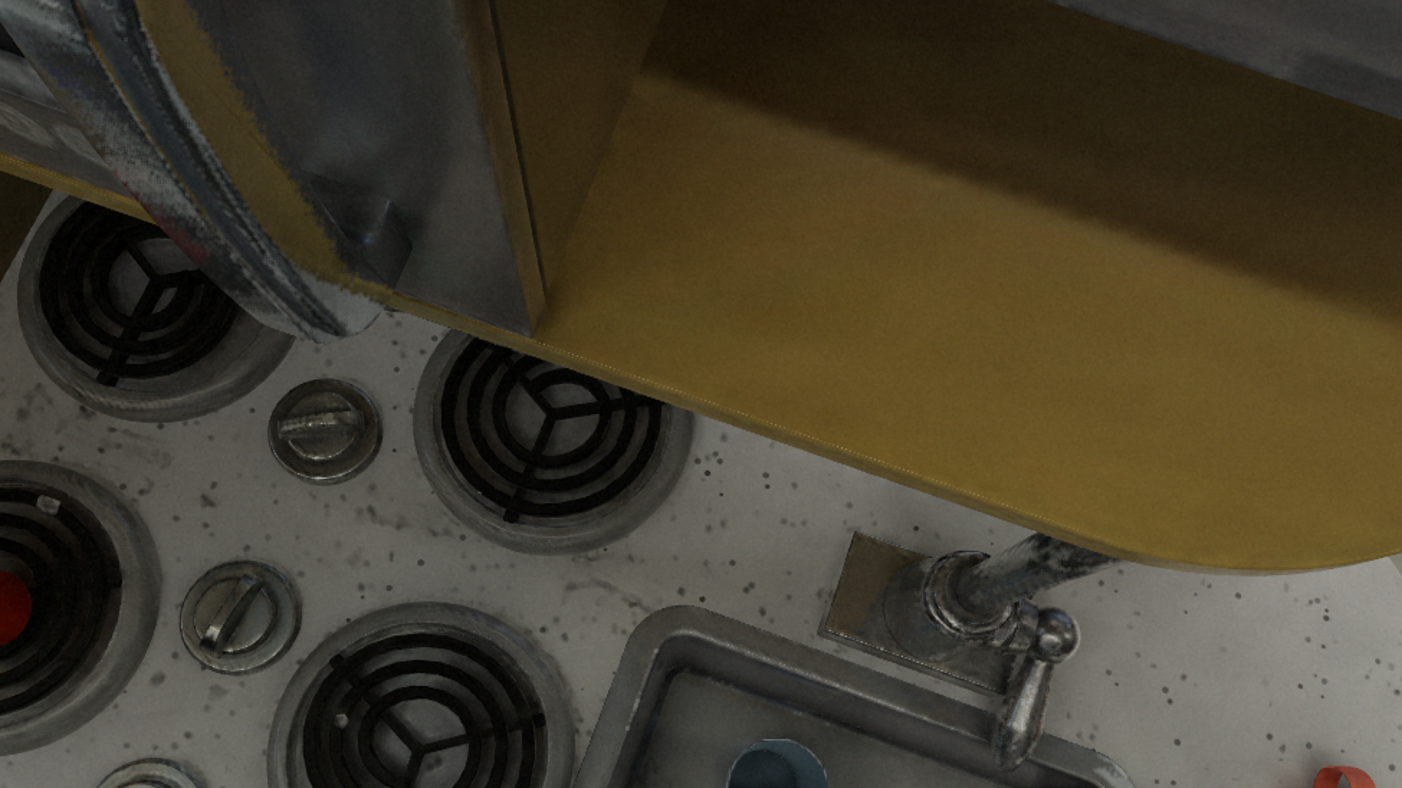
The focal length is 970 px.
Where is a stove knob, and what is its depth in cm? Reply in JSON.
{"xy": [330, 427], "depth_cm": 45.1}
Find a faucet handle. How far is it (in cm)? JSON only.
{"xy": [1046, 633], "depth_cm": 41.2}
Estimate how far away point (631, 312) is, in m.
0.225
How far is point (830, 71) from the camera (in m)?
0.242
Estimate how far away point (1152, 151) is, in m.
0.242
